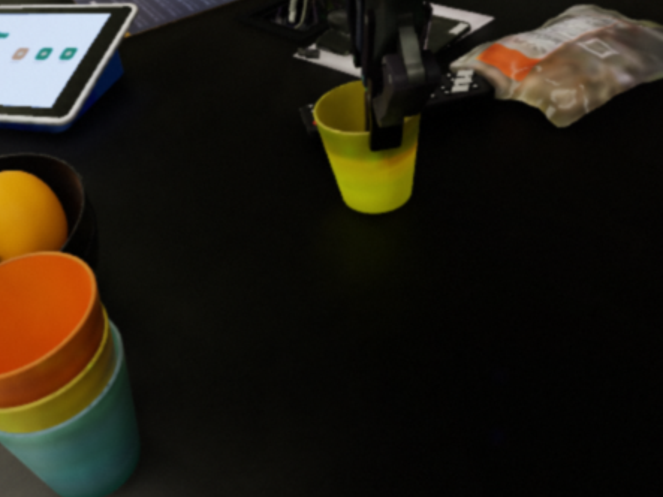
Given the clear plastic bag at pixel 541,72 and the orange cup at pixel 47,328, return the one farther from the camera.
the clear plastic bag
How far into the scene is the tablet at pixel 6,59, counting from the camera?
682 mm
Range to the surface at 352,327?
433 mm
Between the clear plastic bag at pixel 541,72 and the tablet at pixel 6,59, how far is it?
554 mm
